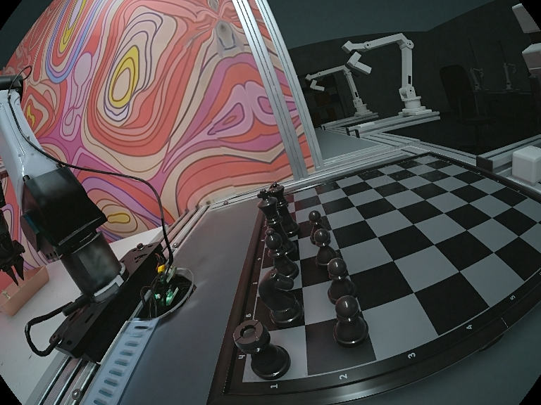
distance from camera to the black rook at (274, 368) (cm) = 8.0
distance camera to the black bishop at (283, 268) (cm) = 14.6
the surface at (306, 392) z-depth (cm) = 6.8
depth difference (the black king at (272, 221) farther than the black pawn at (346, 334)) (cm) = 8.4
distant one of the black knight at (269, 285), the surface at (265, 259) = surface at (265, 259)
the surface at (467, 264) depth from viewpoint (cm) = 9.2
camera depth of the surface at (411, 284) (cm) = 10.3
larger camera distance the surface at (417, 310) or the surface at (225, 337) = surface at (225, 337)
